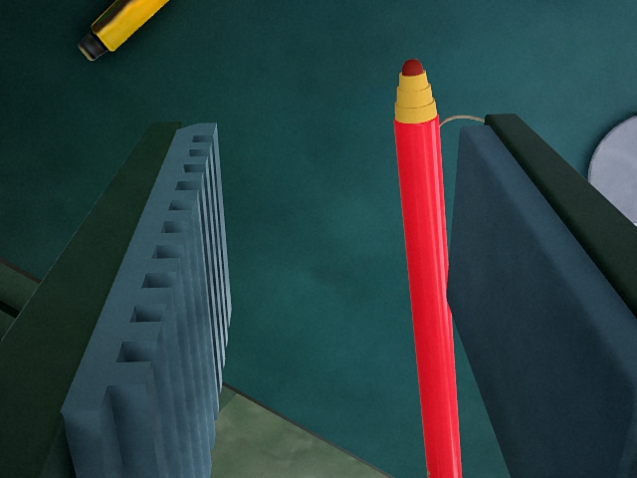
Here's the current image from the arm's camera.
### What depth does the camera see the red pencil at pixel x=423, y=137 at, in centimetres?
About 12.9 cm.

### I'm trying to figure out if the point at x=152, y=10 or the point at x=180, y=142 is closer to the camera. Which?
The point at x=180, y=142 is nearer the lens.

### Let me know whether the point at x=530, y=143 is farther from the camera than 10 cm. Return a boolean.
false

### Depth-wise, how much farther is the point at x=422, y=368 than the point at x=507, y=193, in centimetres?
9.3 cm farther.

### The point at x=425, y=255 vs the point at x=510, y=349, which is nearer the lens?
Going with the point at x=510, y=349.

